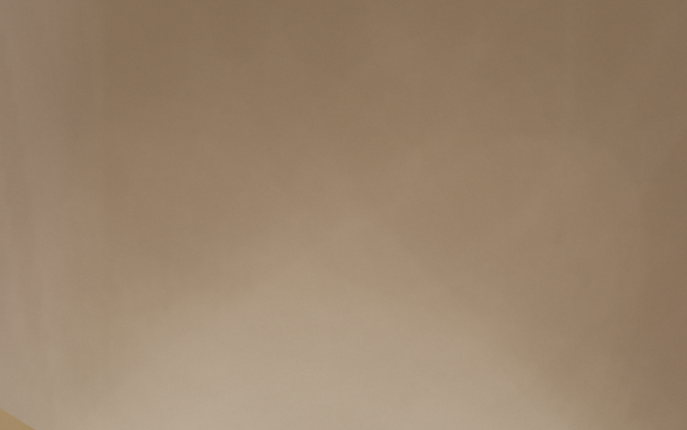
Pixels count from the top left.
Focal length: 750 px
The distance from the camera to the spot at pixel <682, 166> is 6 cm.
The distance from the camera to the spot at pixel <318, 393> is 14 cm.
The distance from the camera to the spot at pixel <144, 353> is 11 cm.
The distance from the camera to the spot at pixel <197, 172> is 9 cm.
